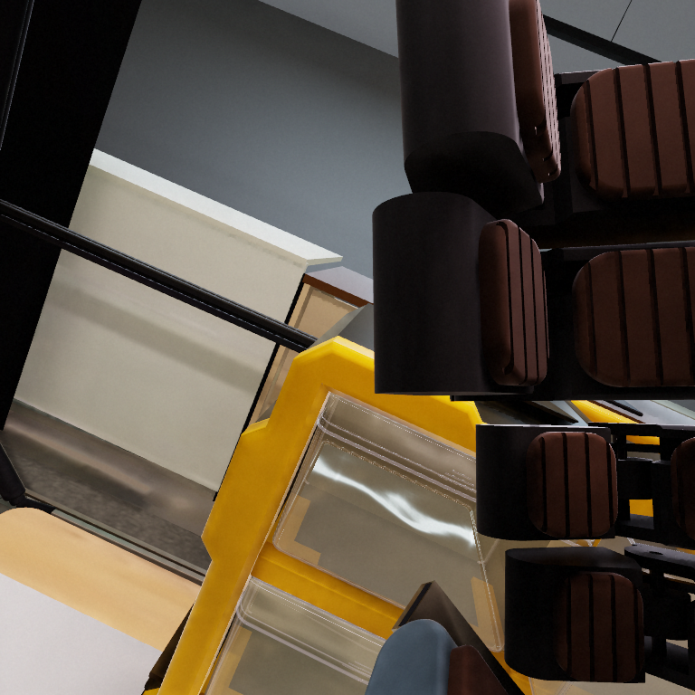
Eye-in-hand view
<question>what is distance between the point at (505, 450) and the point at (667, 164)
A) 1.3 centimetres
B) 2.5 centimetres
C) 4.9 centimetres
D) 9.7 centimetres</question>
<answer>C) 4.9 centimetres</answer>
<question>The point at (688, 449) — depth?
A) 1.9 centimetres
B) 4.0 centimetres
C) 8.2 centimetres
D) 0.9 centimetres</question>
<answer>C) 8.2 centimetres</answer>
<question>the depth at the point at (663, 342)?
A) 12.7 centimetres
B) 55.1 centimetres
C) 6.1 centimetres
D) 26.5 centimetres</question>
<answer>C) 6.1 centimetres</answer>
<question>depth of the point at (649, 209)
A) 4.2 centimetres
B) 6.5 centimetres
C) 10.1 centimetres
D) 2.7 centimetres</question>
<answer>B) 6.5 centimetres</answer>
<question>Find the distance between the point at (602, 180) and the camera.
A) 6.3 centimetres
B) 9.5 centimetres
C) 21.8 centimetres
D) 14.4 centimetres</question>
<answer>A) 6.3 centimetres</answer>
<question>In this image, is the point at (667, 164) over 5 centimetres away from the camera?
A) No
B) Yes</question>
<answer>B) Yes</answer>
